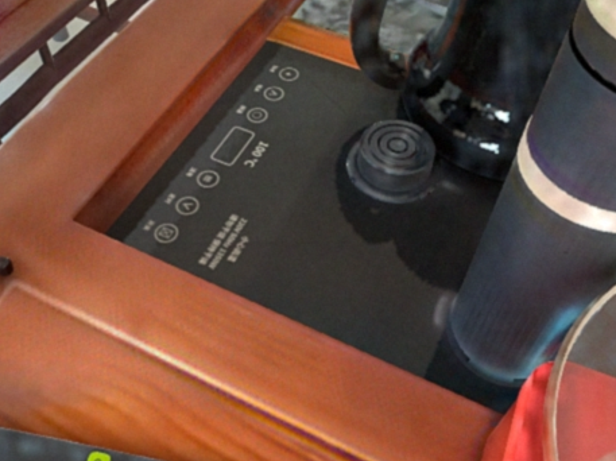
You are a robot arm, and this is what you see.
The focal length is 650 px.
Q: Give the depth of the round black knob at (402, 169) relative to the camera. Measure in mm. Reply in plain English.
A: Looks like 370 millimetres.
Q: Give me the depth of point (584, 140). Measure in mm. Reply in plain English.
A: Looks like 196 millimetres.
Q: camera to point (518, 70) distance pls
Measure in mm. Reply in plain English.
A: I'd estimate 347 millimetres.
Q: Please tell me the depth of point (503, 20) as seen from the camera. Measure in mm. Reply in plain English.
A: 333 millimetres, roughly.
Q: how much further back is point (345, 182) compared to point (330, 313)
Measure in mm. Reply in plain English.
A: Just about 53 millimetres.
Q: Taking depth into account, what's the distance between point (503, 20) and the round black knob at (402, 169), in mm? Reply in plain English.
A: They're about 92 millimetres apart.
Q: how far away is point (453, 282) from point (271, 181)
Measure in mm. Reply in plain English.
A: Best guess: 120 millimetres.
